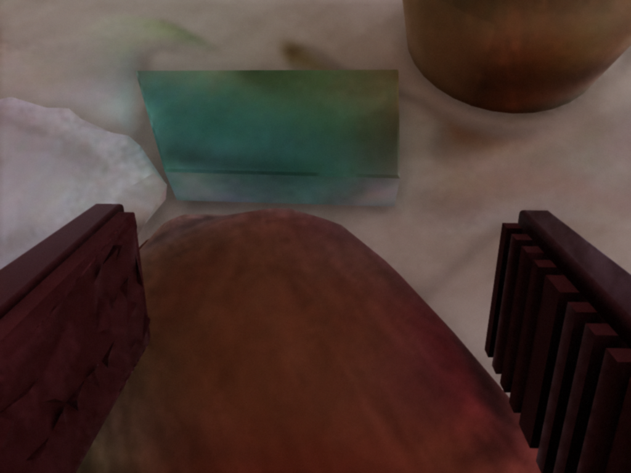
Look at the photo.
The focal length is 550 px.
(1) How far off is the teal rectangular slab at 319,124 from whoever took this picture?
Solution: The range from the camera to the teal rectangular slab at 319,124 is 0.184 metres.
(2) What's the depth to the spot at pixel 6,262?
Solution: The estimated depth of the spot at pixel 6,262 from the camera is 0.150 metres.
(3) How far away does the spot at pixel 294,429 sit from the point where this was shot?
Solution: Along the camera's viewing axis, the spot at pixel 294,429 is 0.097 metres out.
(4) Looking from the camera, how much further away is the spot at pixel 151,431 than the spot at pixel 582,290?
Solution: The difference in camera distance, the spot at pixel 151,431 minus the spot at pixel 582,290, is 0.044 metres.
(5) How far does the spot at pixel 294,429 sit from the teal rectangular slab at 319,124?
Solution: Straight-line distance, the teal rectangular slab at 319,124 to the spot at pixel 294,429: 0.113 metres.
